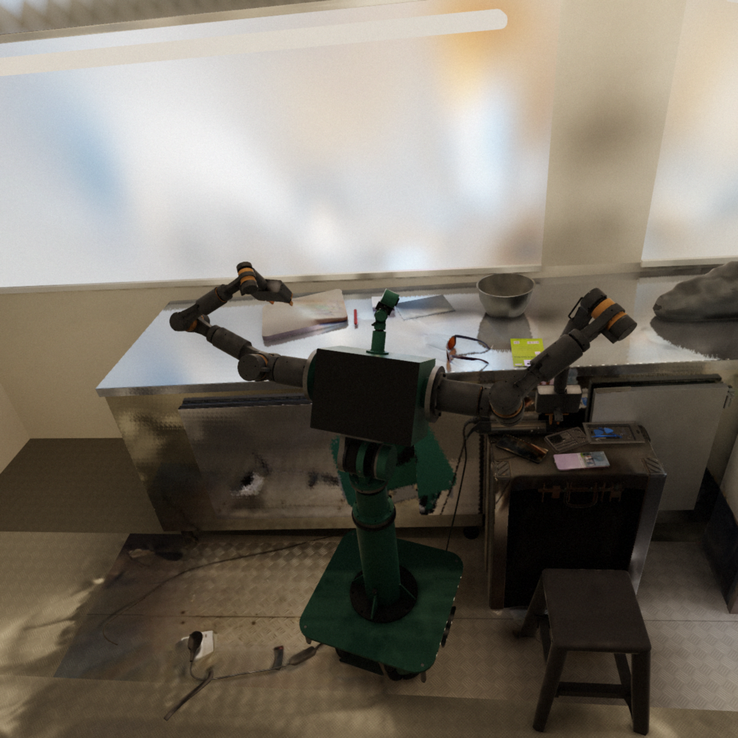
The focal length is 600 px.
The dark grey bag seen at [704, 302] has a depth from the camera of 2.12 m.
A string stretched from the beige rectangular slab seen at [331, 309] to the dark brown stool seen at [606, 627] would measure 1.54 m.
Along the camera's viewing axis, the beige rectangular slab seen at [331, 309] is 2.53 m out.
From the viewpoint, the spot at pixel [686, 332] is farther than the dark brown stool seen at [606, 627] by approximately 0.34 m.
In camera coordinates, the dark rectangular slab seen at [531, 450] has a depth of 2.05 m.
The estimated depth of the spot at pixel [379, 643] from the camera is 2.03 m.
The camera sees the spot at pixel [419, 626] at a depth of 2.07 m.
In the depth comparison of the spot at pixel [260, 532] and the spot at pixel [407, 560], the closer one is the spot at pixel [407, 560].
